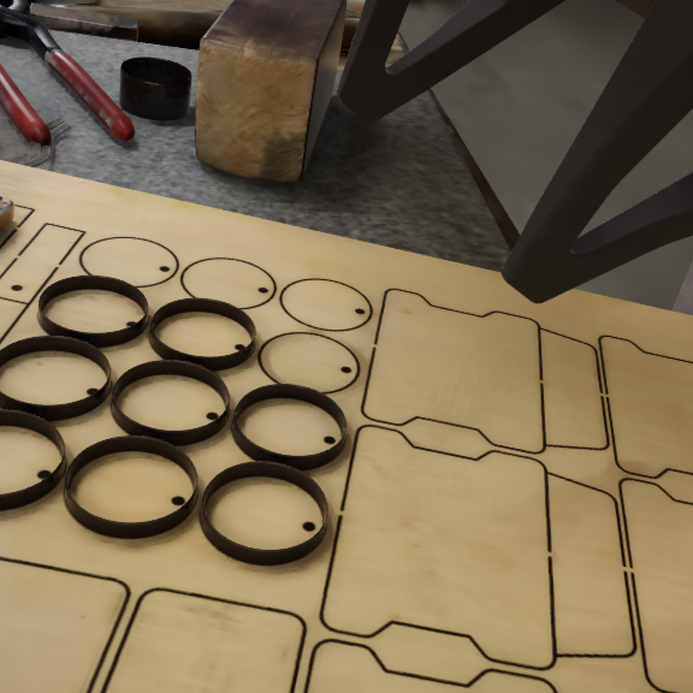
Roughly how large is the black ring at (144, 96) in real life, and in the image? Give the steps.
Physical size ≈ 4.2 cm
Edge pixels: (120, 85), (191, 91)
Size in pixels = √((191 - 120)² + (91 - 85)²) = 71 px
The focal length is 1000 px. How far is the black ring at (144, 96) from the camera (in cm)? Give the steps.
Distance from the camera = focal length · physical size / size in pixels = 1000 · 4.2 / 71 = 59.2 cm
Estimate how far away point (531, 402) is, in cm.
43.3
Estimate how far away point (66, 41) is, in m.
0.685
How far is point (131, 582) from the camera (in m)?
0.308
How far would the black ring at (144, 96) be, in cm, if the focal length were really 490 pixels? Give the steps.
Distance from the camera = focal length · physical size / size in pixels = 490 · 4.2 / 71 = 29.0 cm
